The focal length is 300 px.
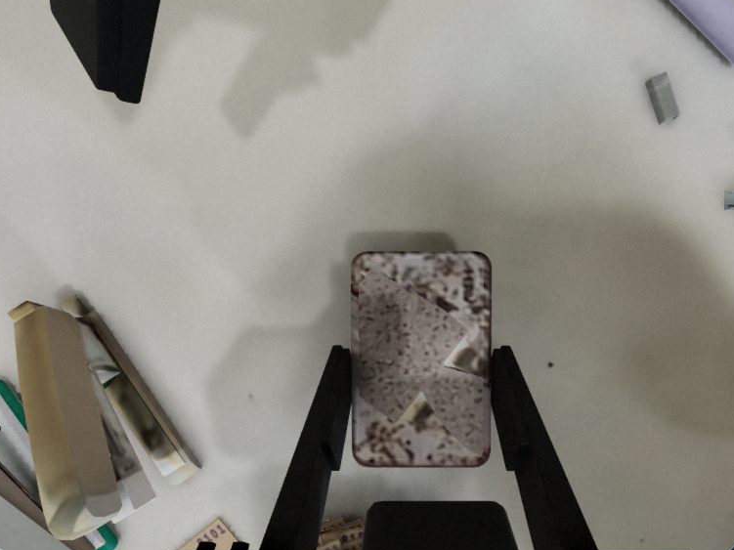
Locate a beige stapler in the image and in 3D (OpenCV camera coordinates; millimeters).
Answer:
[71, 448], at (-123, 78, 143)

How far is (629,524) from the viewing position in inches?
5.52

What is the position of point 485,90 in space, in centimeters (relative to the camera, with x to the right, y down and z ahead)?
(7.3, -10.4, 17.4)

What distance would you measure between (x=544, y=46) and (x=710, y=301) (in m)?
0.179

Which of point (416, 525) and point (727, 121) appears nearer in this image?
point (416, 525)

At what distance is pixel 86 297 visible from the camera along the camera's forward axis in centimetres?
20.2

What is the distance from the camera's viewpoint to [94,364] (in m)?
0.179

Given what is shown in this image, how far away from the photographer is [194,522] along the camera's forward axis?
0.599ft

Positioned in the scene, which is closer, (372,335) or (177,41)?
(372,335)

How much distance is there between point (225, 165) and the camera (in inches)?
7.66

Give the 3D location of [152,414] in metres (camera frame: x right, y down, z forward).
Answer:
(-0.117, 0.083, 0.184)

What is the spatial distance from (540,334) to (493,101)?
0.456ft

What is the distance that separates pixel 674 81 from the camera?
0.157 m

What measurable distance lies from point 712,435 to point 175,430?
32.3 cm

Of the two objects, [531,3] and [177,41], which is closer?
[531,3]

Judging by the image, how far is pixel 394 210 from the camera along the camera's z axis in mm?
177

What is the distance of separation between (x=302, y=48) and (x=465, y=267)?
6.33 inches

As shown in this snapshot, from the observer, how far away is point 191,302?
192mm
